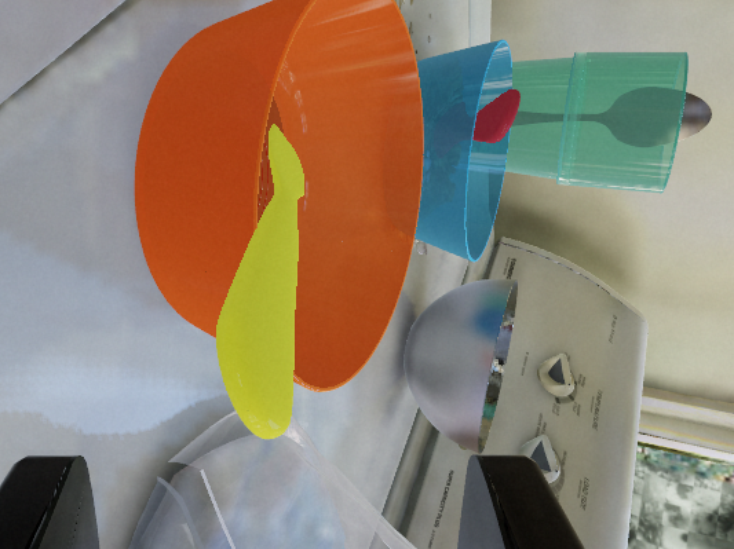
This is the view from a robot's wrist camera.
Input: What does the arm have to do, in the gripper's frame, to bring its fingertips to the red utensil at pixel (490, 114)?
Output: Right: 9 centimeters, up: 1 centimeter, forward: 22 centimeters
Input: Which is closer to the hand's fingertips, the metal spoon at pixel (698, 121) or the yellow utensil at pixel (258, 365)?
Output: The yellow utensil
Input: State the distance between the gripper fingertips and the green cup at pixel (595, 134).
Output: 38 centimeters
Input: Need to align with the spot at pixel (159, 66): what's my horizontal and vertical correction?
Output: Left: 4 centimeters, up: 4 centimeters
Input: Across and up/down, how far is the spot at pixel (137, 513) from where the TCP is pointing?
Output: Left: 5 centimeters, down: 9 centimeters
